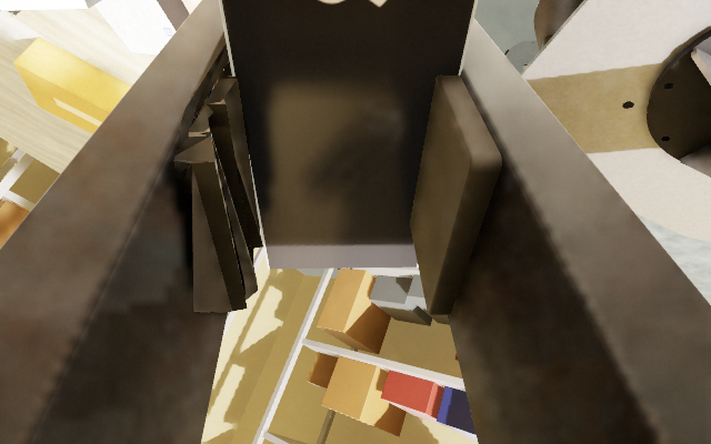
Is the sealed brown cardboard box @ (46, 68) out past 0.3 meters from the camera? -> yes
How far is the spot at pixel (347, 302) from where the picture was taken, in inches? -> 77.6
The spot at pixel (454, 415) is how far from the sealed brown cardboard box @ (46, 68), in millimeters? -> 1464
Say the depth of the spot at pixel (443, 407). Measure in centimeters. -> 147.4
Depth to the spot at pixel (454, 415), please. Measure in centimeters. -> 143.6
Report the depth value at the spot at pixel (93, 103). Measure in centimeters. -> 58.5
